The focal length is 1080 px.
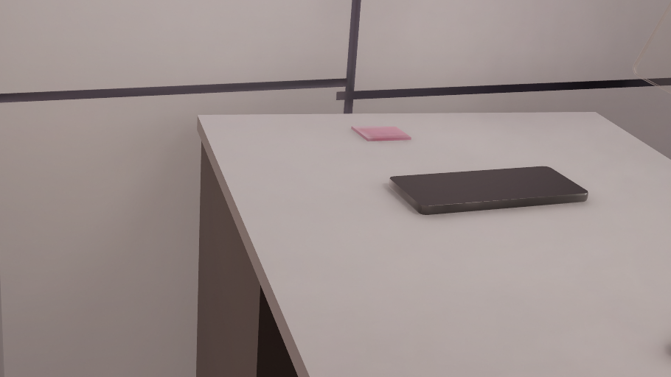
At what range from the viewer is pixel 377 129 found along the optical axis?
1113 mm

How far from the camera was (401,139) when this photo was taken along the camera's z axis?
1092mm

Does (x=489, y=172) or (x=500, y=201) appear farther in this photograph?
(x=489, y=172)

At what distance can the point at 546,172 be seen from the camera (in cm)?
99.9

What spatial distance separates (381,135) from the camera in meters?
1.094

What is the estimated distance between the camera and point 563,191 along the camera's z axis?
3.130 ft

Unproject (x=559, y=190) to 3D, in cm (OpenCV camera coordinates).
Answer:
(19.9, 0.2, 95.5)

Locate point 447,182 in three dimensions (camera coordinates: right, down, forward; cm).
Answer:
(10.0, -0.6, 95.7)

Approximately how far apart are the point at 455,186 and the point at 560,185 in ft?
0.326

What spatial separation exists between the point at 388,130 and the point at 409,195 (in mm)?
203

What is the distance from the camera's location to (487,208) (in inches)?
36.21

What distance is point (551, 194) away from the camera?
37.19 inches

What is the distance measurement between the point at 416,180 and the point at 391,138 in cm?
13.9

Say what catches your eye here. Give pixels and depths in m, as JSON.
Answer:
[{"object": "clear phone case", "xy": [660, 68], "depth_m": 1.129}]

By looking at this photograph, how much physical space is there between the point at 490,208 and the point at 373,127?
23.4 cm

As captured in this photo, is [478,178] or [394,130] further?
[394,130]

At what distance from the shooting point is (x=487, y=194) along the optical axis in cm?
93.3
